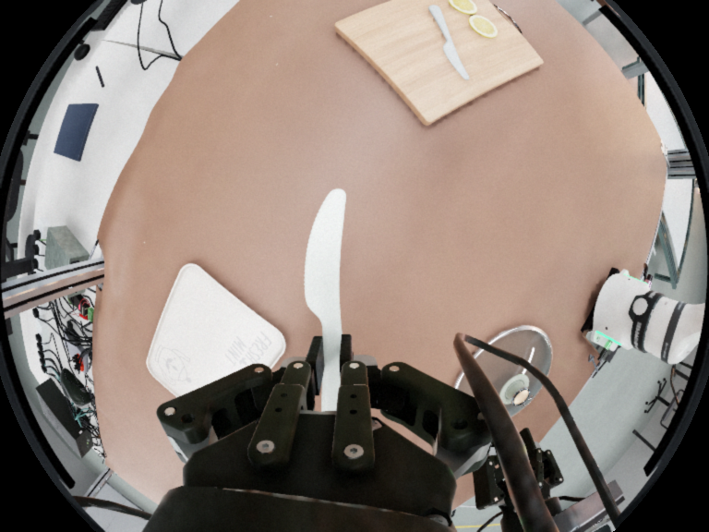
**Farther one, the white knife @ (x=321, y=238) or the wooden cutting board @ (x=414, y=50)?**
wooden cutting board

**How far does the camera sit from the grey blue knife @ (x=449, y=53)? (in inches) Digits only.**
11.4

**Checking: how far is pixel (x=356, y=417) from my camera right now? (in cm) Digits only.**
7.2

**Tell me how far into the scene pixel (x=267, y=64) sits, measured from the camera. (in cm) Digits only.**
31.0

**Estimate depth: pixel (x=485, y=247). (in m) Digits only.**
0.371

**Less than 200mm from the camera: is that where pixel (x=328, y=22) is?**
no

